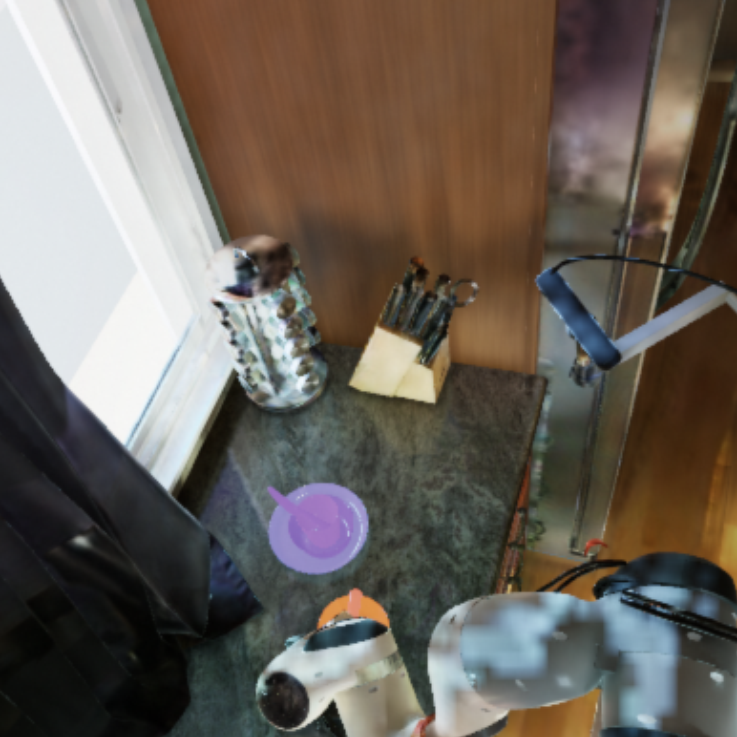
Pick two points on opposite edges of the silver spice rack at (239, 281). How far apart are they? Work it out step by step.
Real size: about 36.6 cm
Opposite edges: (238, 239), (293, 410)
Apparent size = sqrt((293 - 238)^2 + (410 - 239)^2) = 180 px
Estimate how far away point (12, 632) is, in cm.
115.1
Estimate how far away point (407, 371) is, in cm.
160.7
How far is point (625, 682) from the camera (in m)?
0.72
